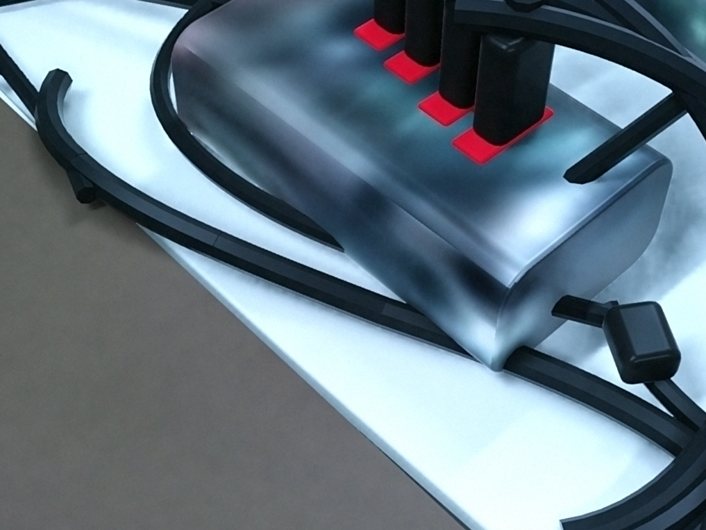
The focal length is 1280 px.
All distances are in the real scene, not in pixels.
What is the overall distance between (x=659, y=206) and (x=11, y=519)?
0.489 feet

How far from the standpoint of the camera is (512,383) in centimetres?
26.8

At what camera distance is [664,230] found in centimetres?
29.6

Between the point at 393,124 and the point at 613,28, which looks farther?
the point at 393,124

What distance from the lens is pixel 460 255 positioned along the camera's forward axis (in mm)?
251

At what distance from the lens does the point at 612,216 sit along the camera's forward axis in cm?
26.1

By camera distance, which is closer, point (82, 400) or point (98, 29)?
point (82, 400)

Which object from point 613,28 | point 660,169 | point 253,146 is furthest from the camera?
point 253,146

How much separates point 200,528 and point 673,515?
0.088m

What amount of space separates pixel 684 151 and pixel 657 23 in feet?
0.249

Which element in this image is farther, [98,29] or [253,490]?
[98,29]

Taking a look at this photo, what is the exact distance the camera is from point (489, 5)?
24.5 centimetres

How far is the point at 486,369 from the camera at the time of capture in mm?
270

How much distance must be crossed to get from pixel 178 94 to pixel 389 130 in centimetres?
5.9

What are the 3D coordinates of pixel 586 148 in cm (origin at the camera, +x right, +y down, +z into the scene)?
(4.9, -2.4, 26.6)

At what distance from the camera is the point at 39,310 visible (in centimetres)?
27.3

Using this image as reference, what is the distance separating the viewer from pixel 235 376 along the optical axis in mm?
262

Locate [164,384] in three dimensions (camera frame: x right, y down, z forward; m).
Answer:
(-0.038, 0.024, 0.261)

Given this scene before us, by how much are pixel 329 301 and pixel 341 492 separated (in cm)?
4.7

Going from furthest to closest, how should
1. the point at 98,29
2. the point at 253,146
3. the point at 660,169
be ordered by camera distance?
the point at 98,29 > the point at 253,146 > the point at 660,169

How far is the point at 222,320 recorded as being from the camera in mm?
271

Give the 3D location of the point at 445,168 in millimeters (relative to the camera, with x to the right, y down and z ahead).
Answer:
(19, -20, 262)

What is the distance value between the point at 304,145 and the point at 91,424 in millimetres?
73
